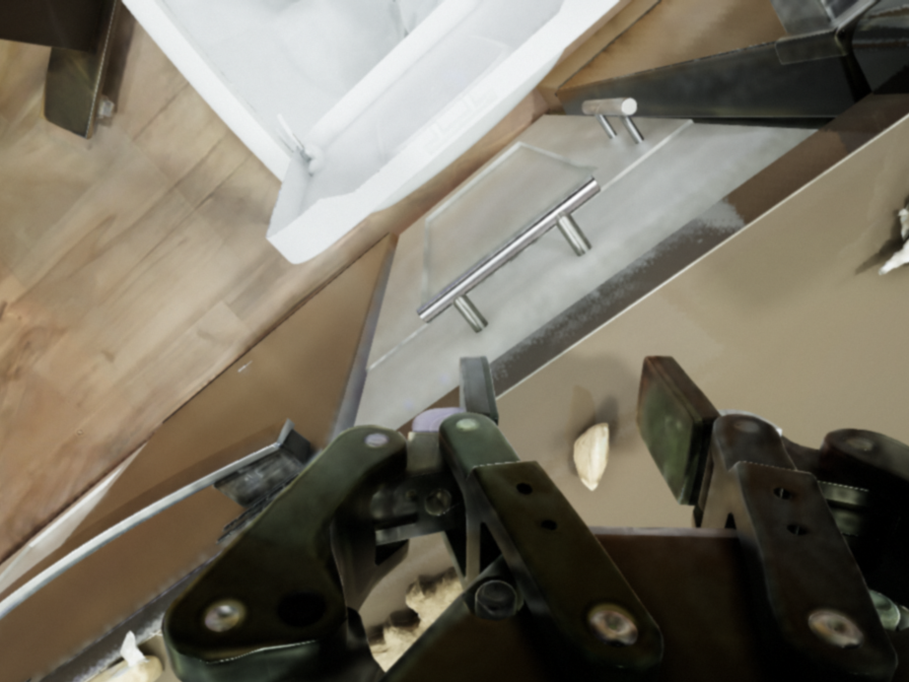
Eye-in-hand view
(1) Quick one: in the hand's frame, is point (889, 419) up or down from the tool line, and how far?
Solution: 53mm down
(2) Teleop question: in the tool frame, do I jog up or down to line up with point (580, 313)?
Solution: Down
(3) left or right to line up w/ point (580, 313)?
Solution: Right
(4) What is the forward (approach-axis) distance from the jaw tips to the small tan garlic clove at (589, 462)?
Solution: About 62mm
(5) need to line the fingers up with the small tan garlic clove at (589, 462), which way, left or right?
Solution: Right
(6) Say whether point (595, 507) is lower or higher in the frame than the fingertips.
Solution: Lower
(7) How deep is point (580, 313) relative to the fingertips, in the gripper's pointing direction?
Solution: About 107mm
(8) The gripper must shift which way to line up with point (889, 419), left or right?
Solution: Right
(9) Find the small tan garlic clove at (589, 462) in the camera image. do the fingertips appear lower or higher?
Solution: Higher
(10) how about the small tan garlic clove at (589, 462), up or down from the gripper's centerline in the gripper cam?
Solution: Down
